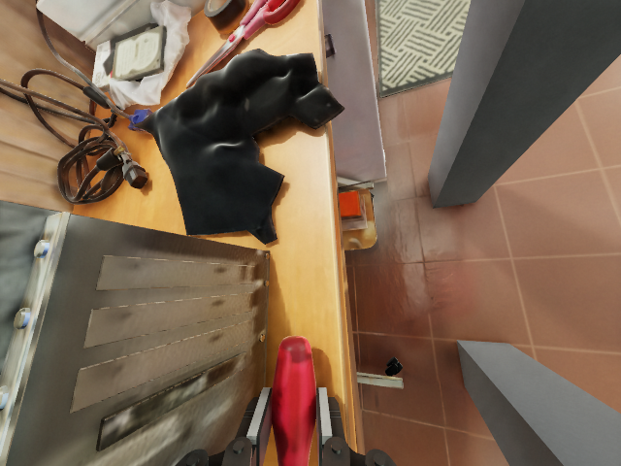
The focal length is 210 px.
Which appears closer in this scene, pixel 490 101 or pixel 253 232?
pixel 253 232

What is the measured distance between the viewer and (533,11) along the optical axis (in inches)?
8.48

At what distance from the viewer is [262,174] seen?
0.199 m

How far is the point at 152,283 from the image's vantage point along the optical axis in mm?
99

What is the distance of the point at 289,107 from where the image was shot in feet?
0.644

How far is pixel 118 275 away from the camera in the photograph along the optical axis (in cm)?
8.8

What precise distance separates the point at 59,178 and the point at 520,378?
3.203 feet

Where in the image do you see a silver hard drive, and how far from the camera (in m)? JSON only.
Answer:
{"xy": [128, 61], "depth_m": 0.327}

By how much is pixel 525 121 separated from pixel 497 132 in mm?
38

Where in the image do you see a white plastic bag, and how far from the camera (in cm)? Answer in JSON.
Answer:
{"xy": [152, 94], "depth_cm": 32.2}

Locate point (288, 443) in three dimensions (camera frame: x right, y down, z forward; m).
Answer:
(-0.013, 0.124, 0.123)

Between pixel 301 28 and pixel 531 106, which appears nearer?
pixel 301 28

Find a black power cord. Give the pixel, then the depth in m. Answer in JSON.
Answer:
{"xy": [117, 172], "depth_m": 0.319}

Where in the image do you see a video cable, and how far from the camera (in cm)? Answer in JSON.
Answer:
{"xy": [134, 118], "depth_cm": 31.3}

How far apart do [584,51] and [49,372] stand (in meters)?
0.537

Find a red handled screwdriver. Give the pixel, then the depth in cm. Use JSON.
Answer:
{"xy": [289, 418], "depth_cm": 12.4}

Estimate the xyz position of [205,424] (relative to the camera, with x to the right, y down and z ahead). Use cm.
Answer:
(-6.0, 10.9, 11.9)

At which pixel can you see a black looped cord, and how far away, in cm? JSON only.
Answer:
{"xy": [29, 74], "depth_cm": 32.1}

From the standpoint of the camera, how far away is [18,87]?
274 millimetres

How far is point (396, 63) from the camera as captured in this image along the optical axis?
3.390ft

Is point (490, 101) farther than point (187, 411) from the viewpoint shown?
Yes

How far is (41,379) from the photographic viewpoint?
6.8 centimetres

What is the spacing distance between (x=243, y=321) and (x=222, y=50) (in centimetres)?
32.9
